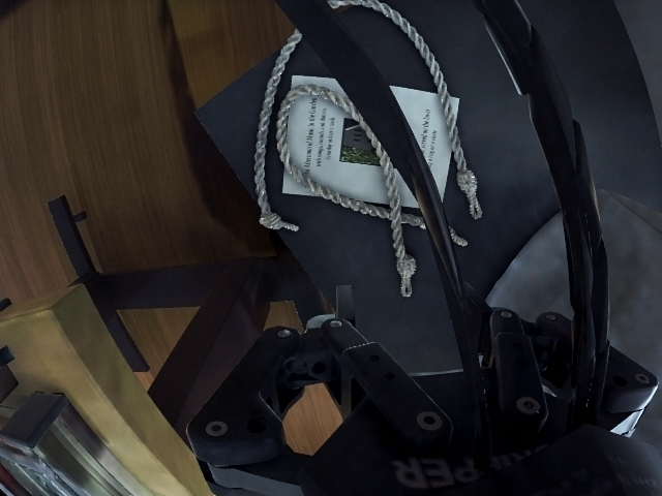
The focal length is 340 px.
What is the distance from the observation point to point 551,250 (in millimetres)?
332

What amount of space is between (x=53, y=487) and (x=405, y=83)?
45.2 centimetres

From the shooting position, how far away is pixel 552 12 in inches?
10.49

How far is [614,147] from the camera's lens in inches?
12.67

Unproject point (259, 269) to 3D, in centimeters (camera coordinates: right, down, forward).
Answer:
(-17.1, 5.1, 78.8)

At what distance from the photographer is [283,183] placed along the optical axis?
356mm

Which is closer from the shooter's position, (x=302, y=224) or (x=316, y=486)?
(x=316, y=486)

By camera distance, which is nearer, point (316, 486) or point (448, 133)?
point (316, 486)

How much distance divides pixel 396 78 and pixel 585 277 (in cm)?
31.9

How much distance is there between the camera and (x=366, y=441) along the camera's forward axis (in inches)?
2.71

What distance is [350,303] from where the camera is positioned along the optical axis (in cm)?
14.0

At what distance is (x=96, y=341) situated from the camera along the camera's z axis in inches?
5.28

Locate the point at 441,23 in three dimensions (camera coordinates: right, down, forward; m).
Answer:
(0.116, -0.237, 0.286)

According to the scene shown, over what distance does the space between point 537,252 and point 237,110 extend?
1.228 feet

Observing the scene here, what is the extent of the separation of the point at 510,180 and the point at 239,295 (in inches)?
20.01

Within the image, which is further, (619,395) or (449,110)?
(449,110)

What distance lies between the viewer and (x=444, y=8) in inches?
11.01
